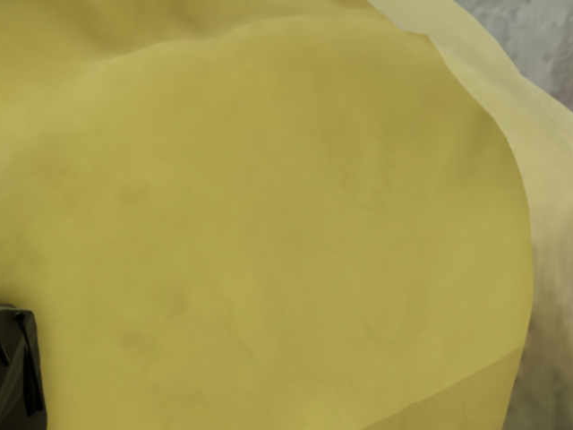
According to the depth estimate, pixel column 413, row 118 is three inches from the camera.
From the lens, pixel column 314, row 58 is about three inches away.
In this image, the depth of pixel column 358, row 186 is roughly four inches.
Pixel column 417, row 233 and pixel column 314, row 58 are one inch apart.
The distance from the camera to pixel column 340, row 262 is four inches.
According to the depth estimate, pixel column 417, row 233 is four inches from the camera.
